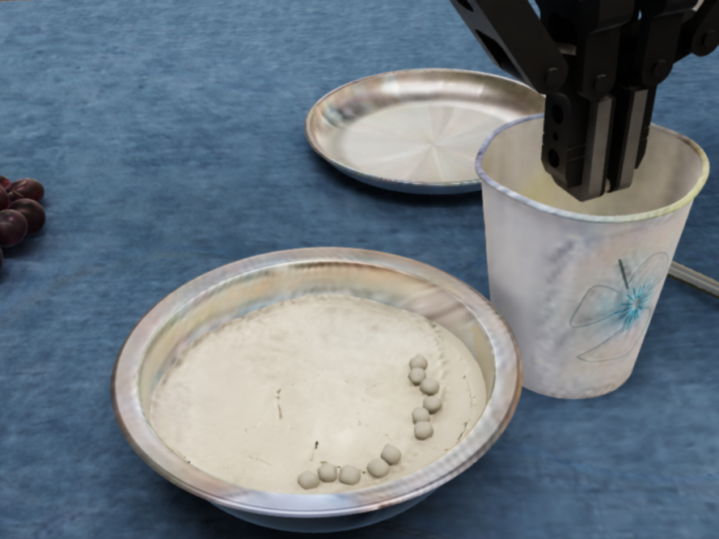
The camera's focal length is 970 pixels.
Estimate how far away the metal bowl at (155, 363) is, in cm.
31.2
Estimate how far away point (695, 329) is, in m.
0.389
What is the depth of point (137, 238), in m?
0.467
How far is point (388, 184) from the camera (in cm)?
47.6
